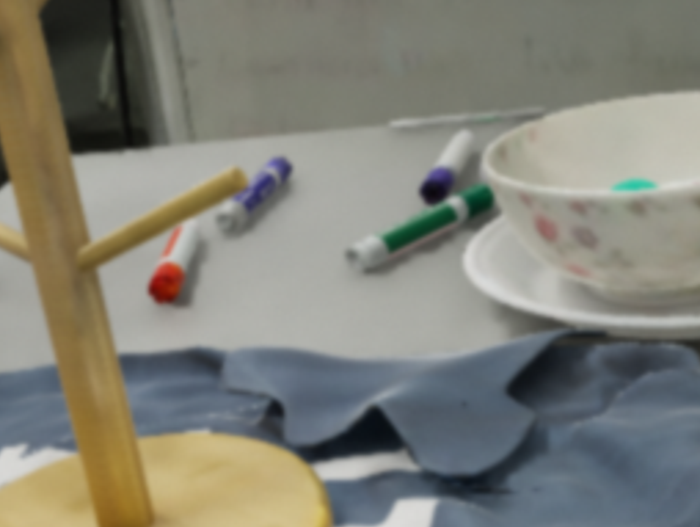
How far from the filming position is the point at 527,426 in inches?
22.69

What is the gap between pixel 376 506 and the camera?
558 mm

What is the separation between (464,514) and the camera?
0.528 meters

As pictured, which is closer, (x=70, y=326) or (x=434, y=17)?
(x=70, y=326)

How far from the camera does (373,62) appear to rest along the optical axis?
67.07 inches

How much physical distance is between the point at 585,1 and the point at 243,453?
3.778 feet

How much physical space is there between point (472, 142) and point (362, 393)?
0.434 metres

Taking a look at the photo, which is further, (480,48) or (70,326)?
(480,48)

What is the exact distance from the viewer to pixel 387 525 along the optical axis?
1.775 feet

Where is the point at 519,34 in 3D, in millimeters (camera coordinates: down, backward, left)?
(-273, -1655, -202)

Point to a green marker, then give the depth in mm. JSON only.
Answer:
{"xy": [403, 235], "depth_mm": 836}

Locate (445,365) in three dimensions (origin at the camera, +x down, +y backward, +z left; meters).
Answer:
(0.046, -0.619, -0.043)

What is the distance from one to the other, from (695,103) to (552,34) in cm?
87.6

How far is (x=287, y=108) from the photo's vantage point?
1.748 m

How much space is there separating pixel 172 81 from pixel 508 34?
426 millimetres

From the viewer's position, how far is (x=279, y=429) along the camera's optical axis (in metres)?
0.622

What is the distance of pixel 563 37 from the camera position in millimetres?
1646
